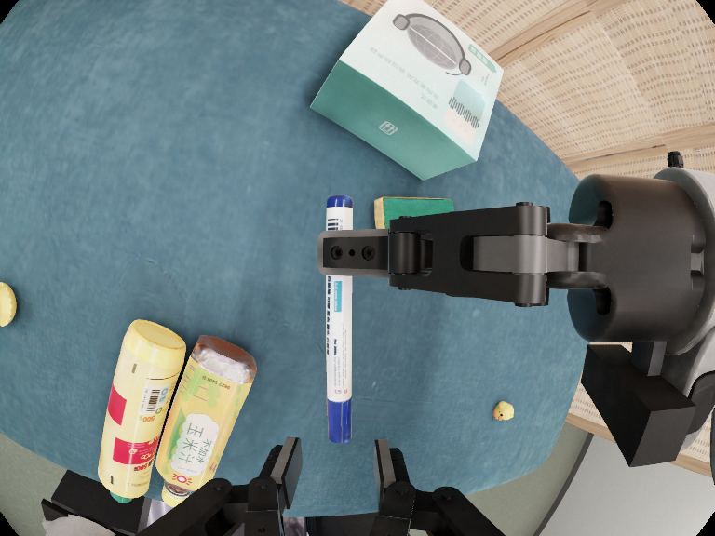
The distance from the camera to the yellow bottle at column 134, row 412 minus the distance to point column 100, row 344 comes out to -3.0 cm.
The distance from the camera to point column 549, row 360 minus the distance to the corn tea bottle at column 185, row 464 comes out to 29.0 cm.
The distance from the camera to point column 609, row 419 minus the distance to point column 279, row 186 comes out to -18.9 cm.
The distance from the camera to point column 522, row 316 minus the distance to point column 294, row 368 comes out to 14.1 cm.
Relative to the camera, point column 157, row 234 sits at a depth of 23.5 cm.
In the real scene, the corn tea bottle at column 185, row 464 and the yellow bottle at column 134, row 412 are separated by 6.7 cm, point to point.
